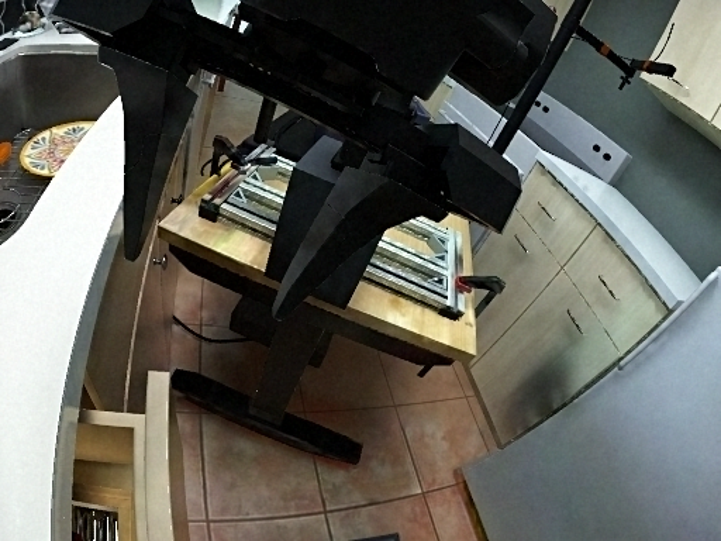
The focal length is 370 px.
How far is the spot at (268,227) from where the picture was taken? Round it. Answer in a sentence.
Its depth is about 0.6 meters.
Estimate depth: the spot at (223,302). Round it. Answer in a sentence.
I'd say 1.4 meters.
Report the depth value at the spot at (252,173). Round it. Answer in a sentence.
It's about 0.7 meters away.
depth of the spot at (447,436)
Round it. Tell me briefly.
1.3 meters or so.
Let me know the depth of the spot at (690,102). Round it. Answer in a sentence.
The depth is 0.8 meters.
Would the spot at (210,307) be more than 3 meters from the camera in this shot?
nope
What's the z-distance of the spot at (209,307) from the camera? Round it. Tell me briefly.
Close to 1.3 meters.
Measure the spot at (447,436) to the spot at (690,102), straight line. Round it. Tell me briefly.
approx 1.5 meters
